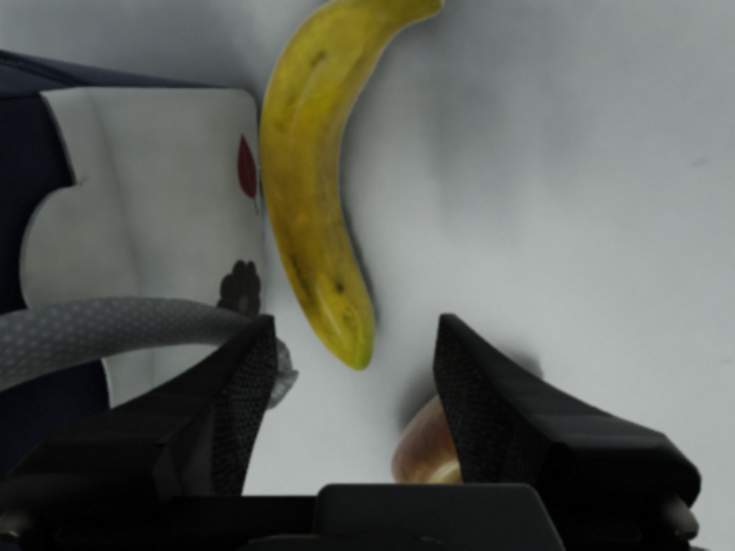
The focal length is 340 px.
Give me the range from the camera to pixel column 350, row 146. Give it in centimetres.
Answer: 18.1
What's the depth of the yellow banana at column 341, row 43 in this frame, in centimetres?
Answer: 13.0
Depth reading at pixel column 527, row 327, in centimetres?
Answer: 19.0
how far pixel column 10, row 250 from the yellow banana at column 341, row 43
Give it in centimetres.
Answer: 12.5
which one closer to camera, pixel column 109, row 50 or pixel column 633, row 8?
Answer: pixel column 633, row 8
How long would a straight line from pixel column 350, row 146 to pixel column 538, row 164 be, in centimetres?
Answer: 9.3
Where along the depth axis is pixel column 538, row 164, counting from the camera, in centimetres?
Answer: 15.8
